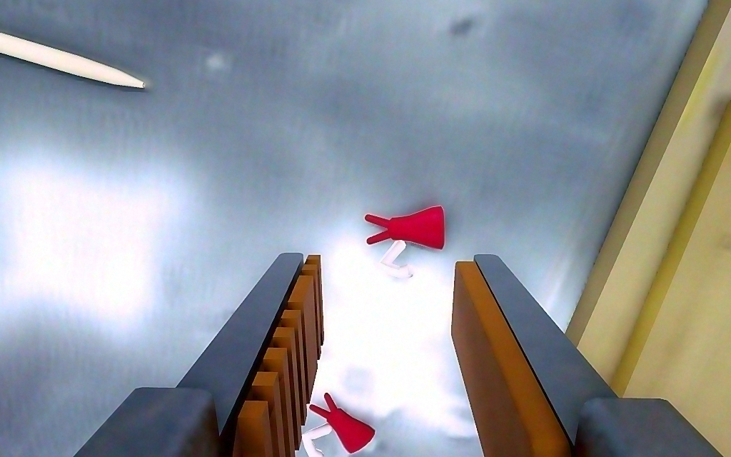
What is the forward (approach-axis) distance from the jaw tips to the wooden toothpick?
approximately 13 millimetres
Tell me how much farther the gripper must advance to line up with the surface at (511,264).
approximately 15 millimetres
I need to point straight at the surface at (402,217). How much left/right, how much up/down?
right: 3 millimetres; up: 10 millimetres
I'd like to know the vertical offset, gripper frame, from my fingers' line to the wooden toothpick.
up: 40 millimetres
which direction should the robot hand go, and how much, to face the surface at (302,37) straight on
left: 15 millimetres; up: 42 millimetres
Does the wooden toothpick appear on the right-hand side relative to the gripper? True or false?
false
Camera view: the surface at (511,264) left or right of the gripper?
right
